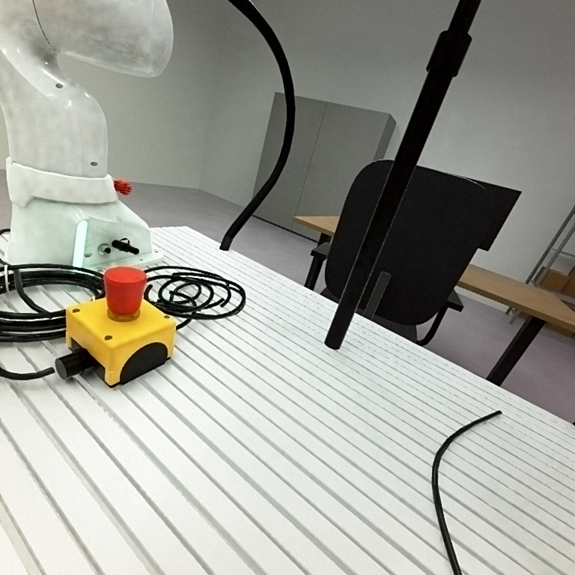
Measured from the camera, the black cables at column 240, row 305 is 16 in away.
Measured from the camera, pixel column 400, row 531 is 9 in away.
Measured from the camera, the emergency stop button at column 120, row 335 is 11 in away.
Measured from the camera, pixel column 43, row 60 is 14 in away.
